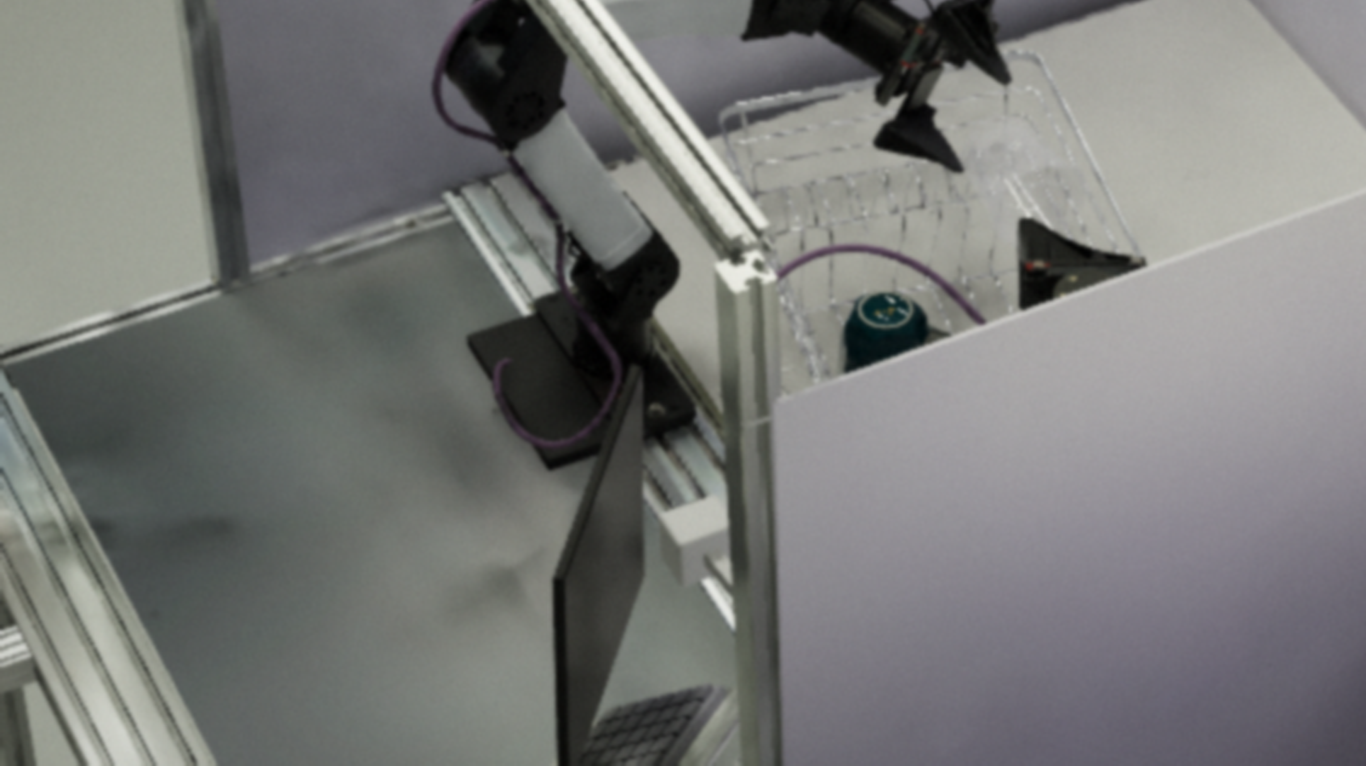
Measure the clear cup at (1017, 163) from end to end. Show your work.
Physical span ≈ 10.5 cm
Edges: (995, 116), (1050, 230)
Apparent span = √((1050 − 995)² + (230 − 116)²) = 127 px
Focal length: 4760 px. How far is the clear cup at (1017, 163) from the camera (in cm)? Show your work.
Distance from the camera = focal length × physical span / apparent span = 4760 × 10.5 / 127 = 393.5 cm
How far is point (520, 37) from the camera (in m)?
3.882
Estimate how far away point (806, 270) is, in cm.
430.6
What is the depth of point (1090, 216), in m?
4.364
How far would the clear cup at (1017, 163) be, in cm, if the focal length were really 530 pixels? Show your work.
Distance from the camera = focal length × physical span / apparent span = 530 × 10.5 / 127 = 43.8 cm
